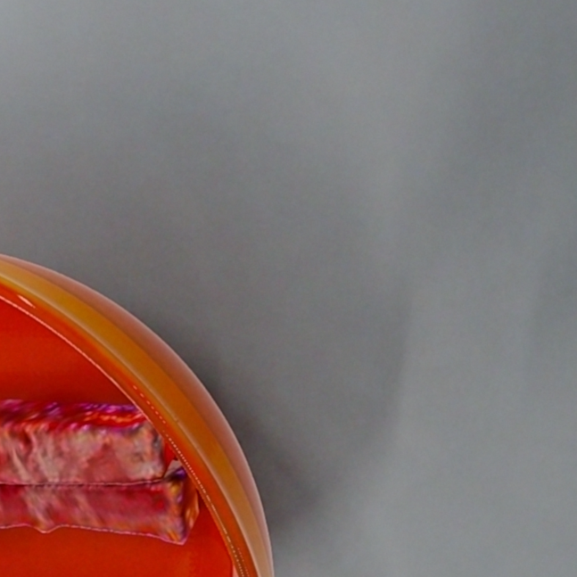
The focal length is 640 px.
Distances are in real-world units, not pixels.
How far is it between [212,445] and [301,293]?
50 mm

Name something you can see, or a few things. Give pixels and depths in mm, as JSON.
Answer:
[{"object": "red strip", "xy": [111, 439], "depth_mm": 160}]

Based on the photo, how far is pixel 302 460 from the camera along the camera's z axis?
6.89 inches

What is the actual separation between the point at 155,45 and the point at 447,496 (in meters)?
0.132

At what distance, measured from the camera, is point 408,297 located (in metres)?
0.151

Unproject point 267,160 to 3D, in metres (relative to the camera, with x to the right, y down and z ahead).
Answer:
(-0.005, -0.030, 0.151)

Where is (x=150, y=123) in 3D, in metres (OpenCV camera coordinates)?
(-0.034, -0.041, 0.157)

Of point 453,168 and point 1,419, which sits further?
point 1,419

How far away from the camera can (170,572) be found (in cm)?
18.6

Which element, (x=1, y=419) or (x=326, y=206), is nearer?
(x=326, y=206)

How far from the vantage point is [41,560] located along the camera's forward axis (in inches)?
7.96

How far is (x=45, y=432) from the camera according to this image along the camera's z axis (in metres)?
0.166

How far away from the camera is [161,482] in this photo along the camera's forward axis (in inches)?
6.38

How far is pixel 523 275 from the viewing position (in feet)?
0.464

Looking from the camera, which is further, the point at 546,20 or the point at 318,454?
the point at 318,454

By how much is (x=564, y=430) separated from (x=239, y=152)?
3.90 inches

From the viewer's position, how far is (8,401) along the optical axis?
0.187m

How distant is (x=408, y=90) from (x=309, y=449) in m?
0.095
